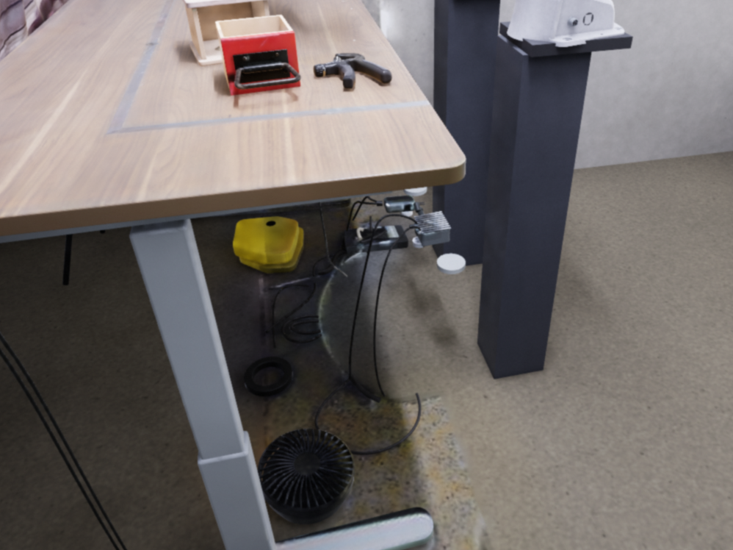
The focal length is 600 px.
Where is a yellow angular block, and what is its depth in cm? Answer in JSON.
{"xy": [266, 237], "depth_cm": 205.4}
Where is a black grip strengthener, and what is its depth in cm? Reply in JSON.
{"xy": [348, 68], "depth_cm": 100.4}
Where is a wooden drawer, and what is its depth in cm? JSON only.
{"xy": [266, 43], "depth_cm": 94.4}
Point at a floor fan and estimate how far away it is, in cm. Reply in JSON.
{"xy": [322, 487], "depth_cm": 125.0}
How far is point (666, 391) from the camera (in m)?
1.55
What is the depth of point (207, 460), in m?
0.96
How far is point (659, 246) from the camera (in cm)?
209.8
